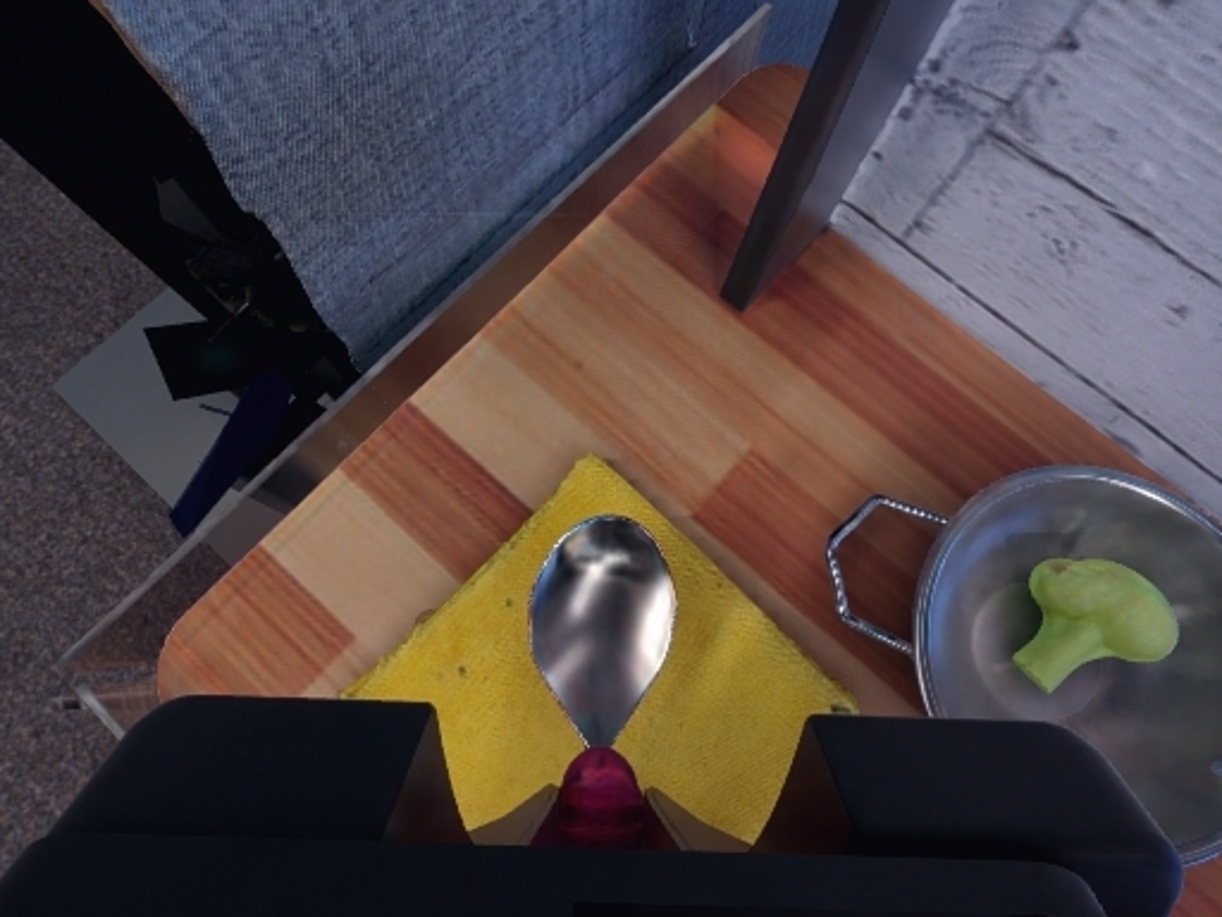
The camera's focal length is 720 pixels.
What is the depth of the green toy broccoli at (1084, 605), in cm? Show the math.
Actual size ≈ 2.8 cm
Opposite edges: (1071, 559), (1100, 657)
Size in the image = √((1100 - 1071)² + (657 - 559)²) = 102 px
Depth = focal length × actual size / size in the image = 720 × 2.8 / 102 = 19.8 cm
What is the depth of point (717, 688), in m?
0.194
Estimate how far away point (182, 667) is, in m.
0.199
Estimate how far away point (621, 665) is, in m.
0.160
